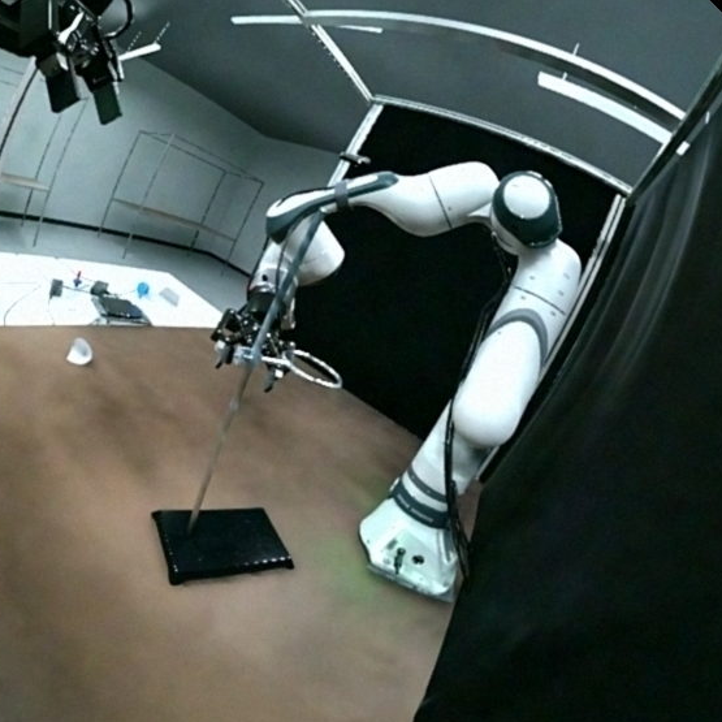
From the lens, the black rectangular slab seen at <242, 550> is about 464 mm away.
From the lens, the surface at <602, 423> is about 492 mm away.
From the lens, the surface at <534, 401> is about 1122 mm away.
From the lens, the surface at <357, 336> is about 1435 mm away.
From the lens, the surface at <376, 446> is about 1083 mm away.
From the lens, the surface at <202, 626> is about 328 mm away.
